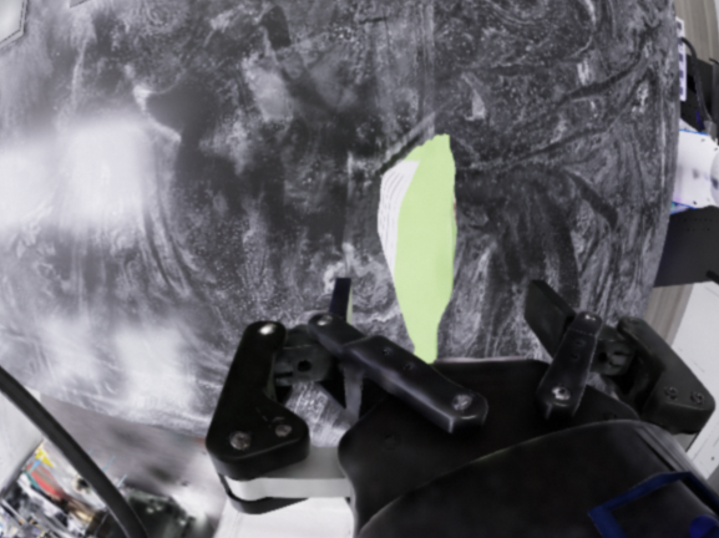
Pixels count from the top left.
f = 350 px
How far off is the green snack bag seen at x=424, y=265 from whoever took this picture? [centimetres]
21.6 centimetres.
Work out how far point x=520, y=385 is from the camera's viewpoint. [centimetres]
8.8 centimetres.
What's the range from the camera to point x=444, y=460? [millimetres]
67 millimetres.
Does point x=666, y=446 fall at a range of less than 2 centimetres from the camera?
Nope.
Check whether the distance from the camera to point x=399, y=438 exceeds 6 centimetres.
Yep.
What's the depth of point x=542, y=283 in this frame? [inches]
6.0 inches.
